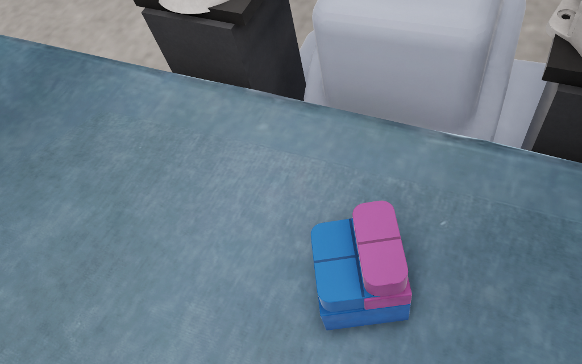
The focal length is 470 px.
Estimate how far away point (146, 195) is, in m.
0.453
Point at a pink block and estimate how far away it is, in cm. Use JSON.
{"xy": [378, 232], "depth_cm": 30.7}
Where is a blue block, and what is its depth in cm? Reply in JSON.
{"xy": [333, 252], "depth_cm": 32.5}
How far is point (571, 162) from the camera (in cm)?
39.5
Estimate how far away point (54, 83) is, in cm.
56.8
